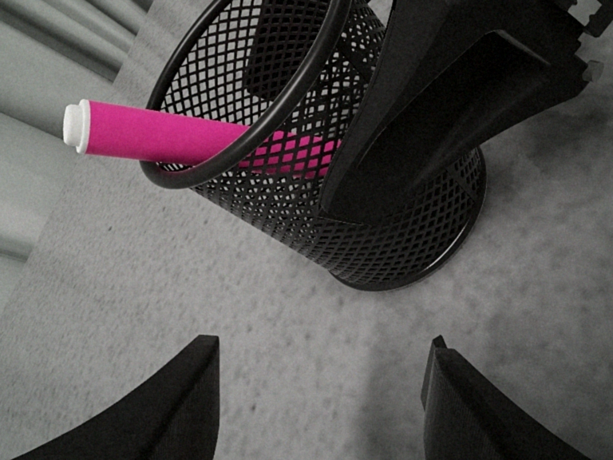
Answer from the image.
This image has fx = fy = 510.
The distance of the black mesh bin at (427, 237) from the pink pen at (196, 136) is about 0.087 m.
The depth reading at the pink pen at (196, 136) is 0.159 m.
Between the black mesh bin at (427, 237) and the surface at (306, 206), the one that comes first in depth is the surface at (306, 206).
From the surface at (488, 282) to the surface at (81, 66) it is 0.607 m.
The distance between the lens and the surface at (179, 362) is 0.098 m.
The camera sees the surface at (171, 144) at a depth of 0.155 m.
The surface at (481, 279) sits 0.181 m from the camera.
